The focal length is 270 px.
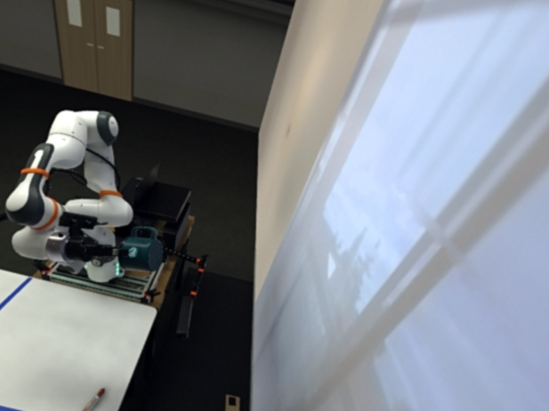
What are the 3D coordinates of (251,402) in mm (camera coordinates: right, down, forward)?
(-190, 1245, 1544)

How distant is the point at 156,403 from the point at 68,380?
83.5 cm

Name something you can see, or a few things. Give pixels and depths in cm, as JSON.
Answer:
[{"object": "dark teal mug", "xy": [146, 248], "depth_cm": 66.9}, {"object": "laptop", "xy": [157, 194], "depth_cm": 145.9}]

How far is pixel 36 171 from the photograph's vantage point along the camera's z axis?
0.629 meters

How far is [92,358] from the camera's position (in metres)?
0.815

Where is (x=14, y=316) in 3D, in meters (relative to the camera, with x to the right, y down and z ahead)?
(-1.053, 0.444, 0.819)

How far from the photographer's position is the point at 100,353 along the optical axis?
0.840 m

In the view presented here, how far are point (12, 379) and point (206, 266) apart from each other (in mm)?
1826

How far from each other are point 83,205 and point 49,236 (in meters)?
0.299

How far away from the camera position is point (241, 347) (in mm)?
1875

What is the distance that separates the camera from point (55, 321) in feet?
2.845

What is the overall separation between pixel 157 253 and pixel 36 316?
0.703m

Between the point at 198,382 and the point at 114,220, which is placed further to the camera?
the point at 198,382

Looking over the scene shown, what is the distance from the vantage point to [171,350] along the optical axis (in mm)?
1637

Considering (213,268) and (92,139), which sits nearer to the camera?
(92,139)

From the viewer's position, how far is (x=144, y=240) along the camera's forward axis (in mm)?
691

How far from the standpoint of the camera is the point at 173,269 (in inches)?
51.02

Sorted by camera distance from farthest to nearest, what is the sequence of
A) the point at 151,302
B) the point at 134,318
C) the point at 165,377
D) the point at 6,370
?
1. the point at 165,377
2. the point at 151,302
3. the point at 134,318
4. the point at 6,370
